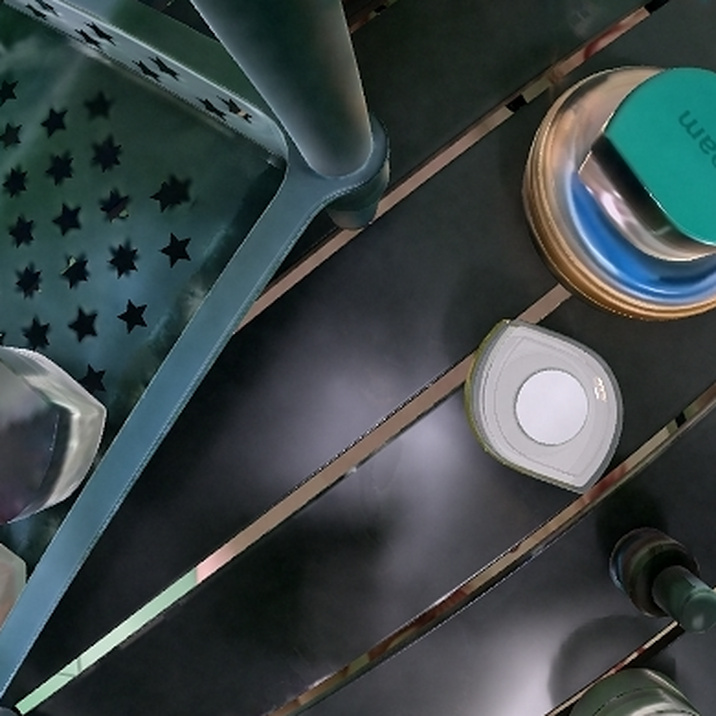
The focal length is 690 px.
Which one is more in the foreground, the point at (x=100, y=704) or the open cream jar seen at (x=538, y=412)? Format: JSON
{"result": "open cream jar seen at (x=538, y=412)"}

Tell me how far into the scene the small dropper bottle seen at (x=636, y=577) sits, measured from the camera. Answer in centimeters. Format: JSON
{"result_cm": 20}

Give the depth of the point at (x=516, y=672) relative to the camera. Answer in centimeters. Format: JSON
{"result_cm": 23}

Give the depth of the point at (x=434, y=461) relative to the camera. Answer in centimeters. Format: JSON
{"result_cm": 24}

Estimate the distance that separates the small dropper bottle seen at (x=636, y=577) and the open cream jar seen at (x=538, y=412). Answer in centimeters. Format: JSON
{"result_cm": 7}

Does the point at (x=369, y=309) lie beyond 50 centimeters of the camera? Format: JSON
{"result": false}

